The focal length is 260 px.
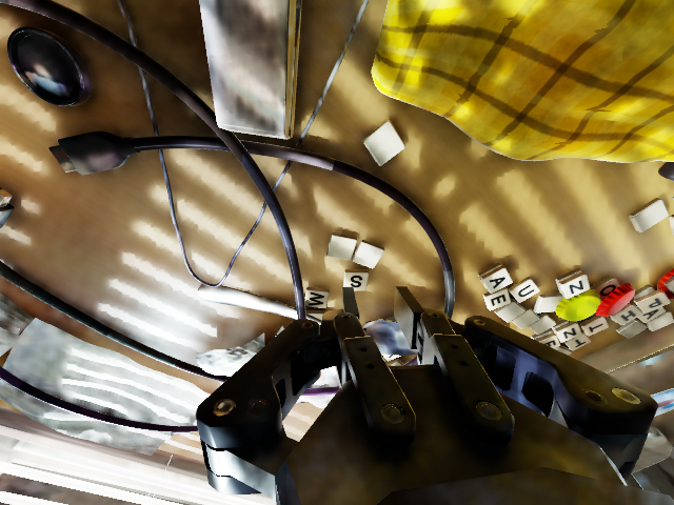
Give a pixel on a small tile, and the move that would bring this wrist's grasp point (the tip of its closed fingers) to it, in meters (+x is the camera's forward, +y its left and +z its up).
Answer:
(360, 275), offset (0.030, 0.006, 0.014)

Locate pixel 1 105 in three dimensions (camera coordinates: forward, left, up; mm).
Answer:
(140, 181, 79)

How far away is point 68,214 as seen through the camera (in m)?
0.172

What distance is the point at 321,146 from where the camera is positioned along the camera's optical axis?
15.6 cm

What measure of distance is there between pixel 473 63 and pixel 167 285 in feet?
0.779

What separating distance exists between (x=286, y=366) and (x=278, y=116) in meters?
0.105

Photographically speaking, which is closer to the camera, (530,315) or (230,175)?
(230,175)

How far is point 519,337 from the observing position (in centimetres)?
10.7

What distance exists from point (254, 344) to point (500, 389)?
0.588ft

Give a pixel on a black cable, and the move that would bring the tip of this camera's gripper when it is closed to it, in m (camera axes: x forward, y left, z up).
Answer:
(94, 147), offset (-0.030, 0.155, 0.088)

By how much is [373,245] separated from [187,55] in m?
0.150

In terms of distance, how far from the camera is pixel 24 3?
112 millimetres

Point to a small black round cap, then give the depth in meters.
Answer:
(51, 81), 0.133 meters

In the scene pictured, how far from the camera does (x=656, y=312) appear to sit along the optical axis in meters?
0.232

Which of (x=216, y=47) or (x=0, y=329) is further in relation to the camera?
(x=0, y=329)

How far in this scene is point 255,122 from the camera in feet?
0.382

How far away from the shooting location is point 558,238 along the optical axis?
0.194 meters

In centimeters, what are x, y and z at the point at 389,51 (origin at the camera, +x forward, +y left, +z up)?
(11.3, -2.3, 8.8)

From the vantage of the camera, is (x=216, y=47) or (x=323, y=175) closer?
(x=216, y=47)

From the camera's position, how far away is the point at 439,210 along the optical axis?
17.9 cm
